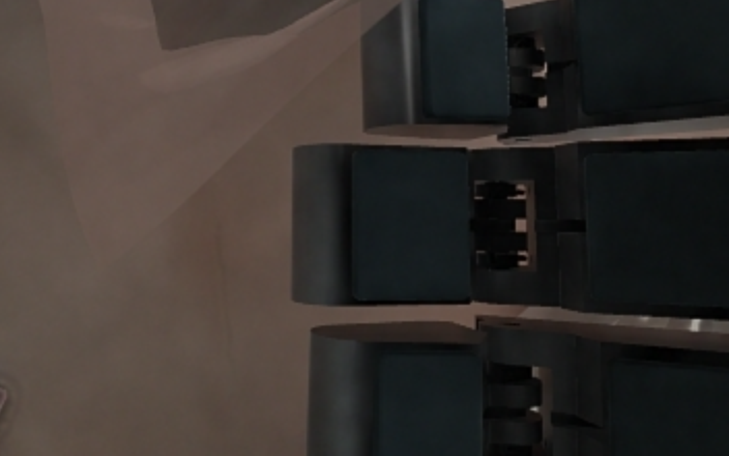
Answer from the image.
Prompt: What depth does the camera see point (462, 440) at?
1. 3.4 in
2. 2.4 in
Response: 1

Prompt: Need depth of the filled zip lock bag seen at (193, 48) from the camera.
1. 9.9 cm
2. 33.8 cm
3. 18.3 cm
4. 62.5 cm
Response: 1

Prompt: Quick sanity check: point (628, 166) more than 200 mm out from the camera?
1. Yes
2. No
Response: 2

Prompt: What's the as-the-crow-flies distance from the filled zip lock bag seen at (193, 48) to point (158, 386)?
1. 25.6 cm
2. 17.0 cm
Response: 2

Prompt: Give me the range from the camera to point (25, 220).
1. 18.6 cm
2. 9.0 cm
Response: 1

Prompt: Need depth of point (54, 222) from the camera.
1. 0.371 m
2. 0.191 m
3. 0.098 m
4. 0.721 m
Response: 2

